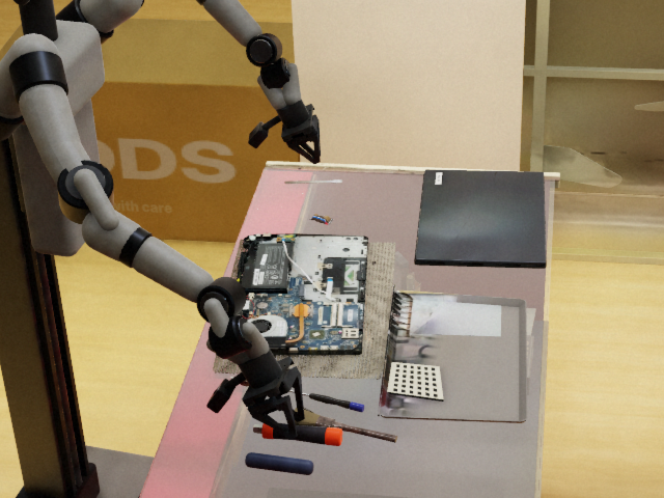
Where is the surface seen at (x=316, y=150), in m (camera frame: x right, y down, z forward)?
(-0.031, -0.202, 3.035)

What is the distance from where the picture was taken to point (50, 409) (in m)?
3.040

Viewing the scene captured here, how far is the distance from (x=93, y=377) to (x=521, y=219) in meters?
1.560

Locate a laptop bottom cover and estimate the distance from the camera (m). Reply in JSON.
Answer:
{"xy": [469, 358], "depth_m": 2.563}

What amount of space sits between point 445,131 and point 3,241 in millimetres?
1722

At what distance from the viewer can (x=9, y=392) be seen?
3.044 m

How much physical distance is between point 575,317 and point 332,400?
1.816m

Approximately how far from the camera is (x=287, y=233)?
2910 mm

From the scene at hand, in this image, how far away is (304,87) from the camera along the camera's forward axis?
421.5 centimetres

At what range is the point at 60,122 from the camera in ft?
7.779

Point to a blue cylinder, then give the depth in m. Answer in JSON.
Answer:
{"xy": [278, 465], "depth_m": 2.322}

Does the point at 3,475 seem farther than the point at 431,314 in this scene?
Yes

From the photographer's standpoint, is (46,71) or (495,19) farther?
(495,19)

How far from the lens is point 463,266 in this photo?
109.32 inches

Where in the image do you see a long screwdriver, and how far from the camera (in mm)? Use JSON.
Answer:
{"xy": [361, 408], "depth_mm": 2445}

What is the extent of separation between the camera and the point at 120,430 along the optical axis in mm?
3807

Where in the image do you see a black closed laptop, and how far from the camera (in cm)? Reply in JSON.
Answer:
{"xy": [490, 217], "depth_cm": 289.9}

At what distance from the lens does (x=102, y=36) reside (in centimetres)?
272.5

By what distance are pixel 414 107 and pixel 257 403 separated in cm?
201.0

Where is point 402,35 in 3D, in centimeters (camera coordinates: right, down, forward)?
(19.4, -59.0, 408.3)

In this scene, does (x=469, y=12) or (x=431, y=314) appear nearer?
(x=431, y=314)

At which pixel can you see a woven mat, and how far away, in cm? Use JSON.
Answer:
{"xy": [375, 305], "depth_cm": 271.0}
